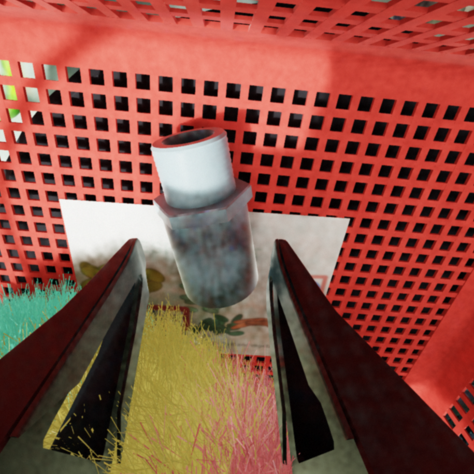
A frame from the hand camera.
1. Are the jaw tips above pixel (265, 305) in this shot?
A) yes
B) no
A
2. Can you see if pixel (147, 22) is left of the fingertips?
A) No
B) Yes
B
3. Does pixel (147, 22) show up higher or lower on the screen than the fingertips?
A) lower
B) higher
B
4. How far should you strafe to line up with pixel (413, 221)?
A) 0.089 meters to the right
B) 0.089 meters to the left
A
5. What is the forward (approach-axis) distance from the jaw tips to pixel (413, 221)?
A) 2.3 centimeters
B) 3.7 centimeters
A
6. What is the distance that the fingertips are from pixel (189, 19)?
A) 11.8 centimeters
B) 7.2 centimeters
B
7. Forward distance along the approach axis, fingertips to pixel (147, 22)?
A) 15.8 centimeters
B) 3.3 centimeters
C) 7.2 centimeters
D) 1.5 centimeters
B
